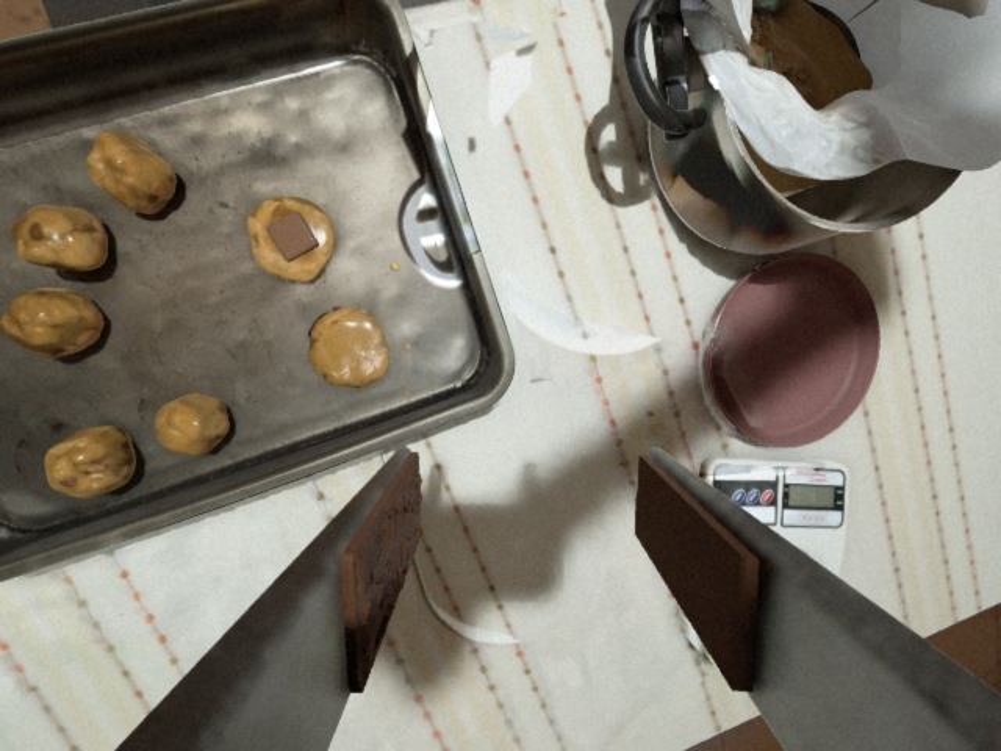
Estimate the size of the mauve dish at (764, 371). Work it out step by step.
Physical span ≈ 18.2 cm
Edges: (724, 418), (861, 280)
Apparent span = √((861 − 724)² + (418 − 280)²) = 194 px
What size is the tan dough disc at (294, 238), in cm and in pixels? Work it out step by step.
Physical span ≈ 5.9 cm
Edges: (250, 238), (334, 238)
Apparent span = 334 − 250 = 84 px
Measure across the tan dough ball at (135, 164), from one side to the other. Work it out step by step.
Physical span ≈ 4.2 cm
Edges: (112, 196), (149, 146)
Apparent span = √((149 − 112)² + (196 − 146)²) = 62 px
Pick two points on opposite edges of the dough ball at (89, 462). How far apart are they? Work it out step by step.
Physical span ≈ 4.7 cm
Edges: (81, 430), (99, 495)
Apparent span = √((99 − 81)² + (495 − 430)²) = 67 px
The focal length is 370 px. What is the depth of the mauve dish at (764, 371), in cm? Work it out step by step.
Depth = focal length × physical span / apparent span = 370 × 18.2 / 194 = 34.7 cm
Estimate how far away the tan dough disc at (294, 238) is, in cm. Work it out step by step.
Depth = focal length × physical span / apparent span = 370 × 5.9 / 84 = 26.0 cm
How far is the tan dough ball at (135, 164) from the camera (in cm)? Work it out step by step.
Depth = focal length × physical span / apparent span = 370 × 4.2 / 62 = 25.1 cm
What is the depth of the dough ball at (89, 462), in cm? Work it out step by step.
Depth = focal length × physical span / apparent span = 370 × 4.7 / 67 = 26.0 cm
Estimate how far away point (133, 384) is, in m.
0.281
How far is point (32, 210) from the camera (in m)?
0.239
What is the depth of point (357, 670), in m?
0.061
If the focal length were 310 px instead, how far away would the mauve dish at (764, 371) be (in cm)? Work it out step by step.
Depth = focal length × physical span / apparent span = 310 × 18.2 / 194 = 29.1 cm
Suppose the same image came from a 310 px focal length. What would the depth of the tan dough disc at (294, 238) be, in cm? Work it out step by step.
Depth = focal length × physical span / apparent span = 310 × 5.9 / 84 = 21.8 cm
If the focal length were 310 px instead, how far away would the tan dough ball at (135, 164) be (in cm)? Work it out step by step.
Depth = focal length × physical span / apparent span = 310 × 4.2 / 62 = 21.0 cm
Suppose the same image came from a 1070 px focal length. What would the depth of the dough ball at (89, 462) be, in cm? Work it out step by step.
Depth = focal length × physical span / apparent span = 1070 × 4.7 / 67 = 75.1 cm
